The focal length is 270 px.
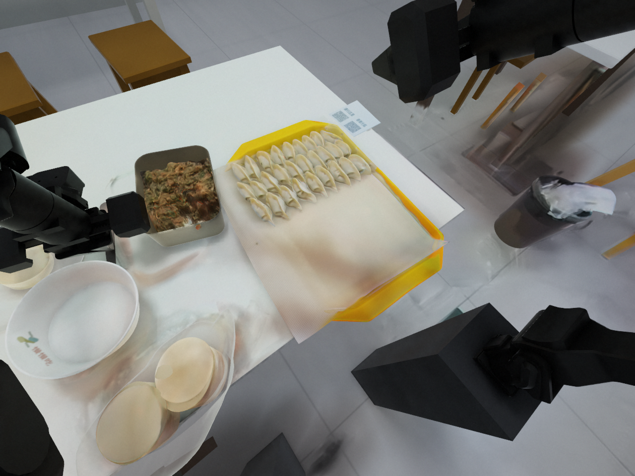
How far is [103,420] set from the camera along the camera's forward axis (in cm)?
29.6

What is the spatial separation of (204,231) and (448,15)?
418 mm

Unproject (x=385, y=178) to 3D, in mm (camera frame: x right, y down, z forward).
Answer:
(141, -123, 557)

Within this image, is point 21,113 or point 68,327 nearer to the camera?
point 68,327

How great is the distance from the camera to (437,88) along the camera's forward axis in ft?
0.673

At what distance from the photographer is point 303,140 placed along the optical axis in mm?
594

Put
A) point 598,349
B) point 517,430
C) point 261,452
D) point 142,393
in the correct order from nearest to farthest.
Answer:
point 598,349 < point 142,393 < point 517,430 < point 261,452

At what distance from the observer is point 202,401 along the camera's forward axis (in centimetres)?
31.7

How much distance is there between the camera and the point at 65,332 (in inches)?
14.21

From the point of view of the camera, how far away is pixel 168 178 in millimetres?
481

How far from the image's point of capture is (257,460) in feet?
2.594

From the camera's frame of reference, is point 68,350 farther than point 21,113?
No

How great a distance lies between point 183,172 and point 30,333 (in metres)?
0.305

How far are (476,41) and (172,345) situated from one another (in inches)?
17.30

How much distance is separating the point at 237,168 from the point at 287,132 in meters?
0.147

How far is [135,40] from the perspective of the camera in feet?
4.077

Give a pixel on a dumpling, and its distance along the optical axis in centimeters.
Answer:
(324, 172), 53.9 centimeters

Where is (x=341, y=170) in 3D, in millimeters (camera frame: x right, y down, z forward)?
(47, -135, 543)
